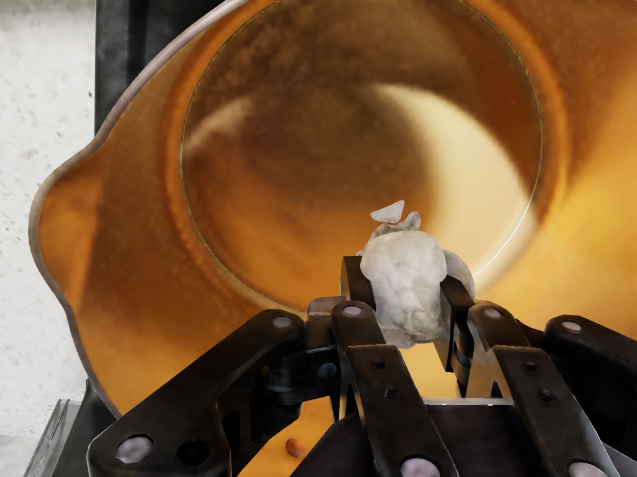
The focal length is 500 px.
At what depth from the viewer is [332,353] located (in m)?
0.126

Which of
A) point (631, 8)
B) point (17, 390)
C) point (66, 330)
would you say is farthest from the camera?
point (17, 390)

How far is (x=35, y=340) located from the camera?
388mm

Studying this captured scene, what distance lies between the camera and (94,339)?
16.9cm

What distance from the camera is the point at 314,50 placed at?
24.1cm

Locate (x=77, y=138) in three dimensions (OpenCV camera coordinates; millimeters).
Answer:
(-151, -63, 312)

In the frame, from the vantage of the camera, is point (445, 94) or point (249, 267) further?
point (249, 267)

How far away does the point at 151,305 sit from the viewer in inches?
8.75

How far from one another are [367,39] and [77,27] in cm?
16.6

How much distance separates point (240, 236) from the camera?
28.9cm

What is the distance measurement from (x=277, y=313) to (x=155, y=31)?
18.2 centimetres

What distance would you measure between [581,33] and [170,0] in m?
0.180

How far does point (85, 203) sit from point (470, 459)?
0.130 metres

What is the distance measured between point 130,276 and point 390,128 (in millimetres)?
148

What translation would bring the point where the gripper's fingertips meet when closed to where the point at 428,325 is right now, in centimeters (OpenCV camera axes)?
(0.6, 0.9, -3.4)

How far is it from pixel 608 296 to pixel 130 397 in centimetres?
21.2

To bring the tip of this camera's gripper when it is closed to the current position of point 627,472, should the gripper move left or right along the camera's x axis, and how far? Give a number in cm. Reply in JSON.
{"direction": "right", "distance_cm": 2.7}

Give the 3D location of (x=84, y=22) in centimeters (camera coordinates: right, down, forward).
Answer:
(-13.1, -12.2, 28.0)

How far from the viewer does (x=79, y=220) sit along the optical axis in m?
0.156

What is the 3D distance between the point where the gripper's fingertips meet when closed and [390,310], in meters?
0.031

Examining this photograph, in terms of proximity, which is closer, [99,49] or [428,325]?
[428,325]

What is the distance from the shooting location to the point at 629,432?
0.113 m

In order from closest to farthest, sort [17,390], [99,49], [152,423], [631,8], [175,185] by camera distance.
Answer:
[152,423] → [631,8] → [99,49] → [175,185] → [17,390]

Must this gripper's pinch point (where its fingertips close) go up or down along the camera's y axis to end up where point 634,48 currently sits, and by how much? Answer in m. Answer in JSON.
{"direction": "up", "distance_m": 0.076}

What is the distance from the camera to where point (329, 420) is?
0.852 feet

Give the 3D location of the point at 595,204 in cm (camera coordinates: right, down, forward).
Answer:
(13.6, -1.7, 24.5)

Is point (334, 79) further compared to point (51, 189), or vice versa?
point (334, 79)
